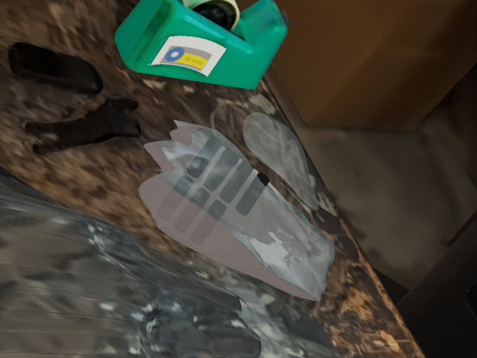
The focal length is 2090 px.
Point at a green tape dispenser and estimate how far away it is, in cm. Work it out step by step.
Pixel: (247, 44)
Edge pixels: (116, 44), (281, 44)
Size in the image = 281 - 116 = 165 px
Actual size: about 20.5 cm
Distance from the camera = focal length * actual size / size in the image = 2090 * 20.5 / 165 = 259.7 cm
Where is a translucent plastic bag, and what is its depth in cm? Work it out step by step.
Pixel: (208, 184)
Edge pixels: (151, 142), (311, 299)
Size in the image = sqrt((311 - 151)^2 + (299 - 142)^2) = 224 px
Actual size: about 26.0 cm
Distance from the camera = focal length * actual size / size in the image = 2090 * 26.0 / 224 = 242.6 cm
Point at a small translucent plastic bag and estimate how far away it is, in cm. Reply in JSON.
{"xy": [270, 146], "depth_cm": 254.5}
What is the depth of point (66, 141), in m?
2.37
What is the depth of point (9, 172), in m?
2.27
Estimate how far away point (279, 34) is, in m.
2.56
